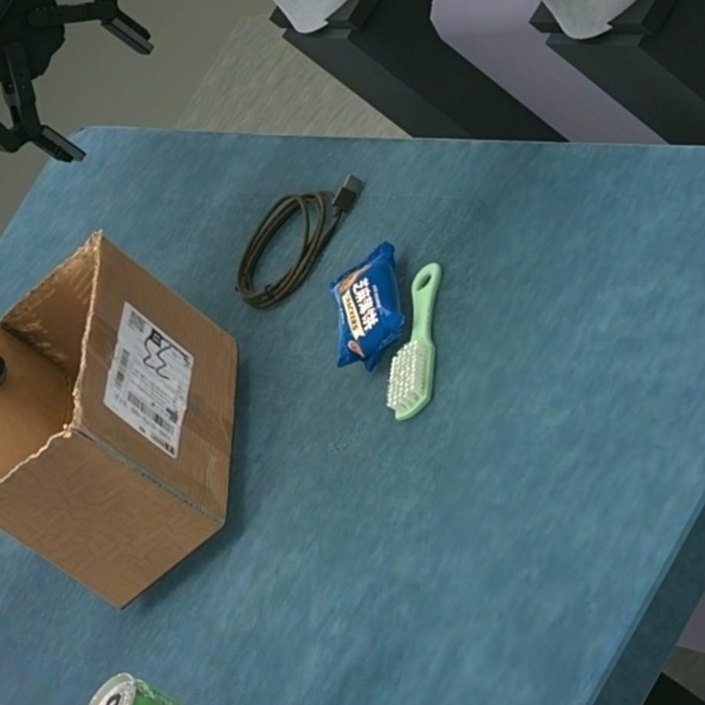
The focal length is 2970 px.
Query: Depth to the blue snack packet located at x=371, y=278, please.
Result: 7.5 ft
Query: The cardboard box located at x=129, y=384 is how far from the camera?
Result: 7.5 ft
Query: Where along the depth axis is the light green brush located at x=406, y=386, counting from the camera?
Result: 7.1 ft
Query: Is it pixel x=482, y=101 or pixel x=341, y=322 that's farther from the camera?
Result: pixel x=482, y=101
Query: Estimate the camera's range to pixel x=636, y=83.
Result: 7.6 ft
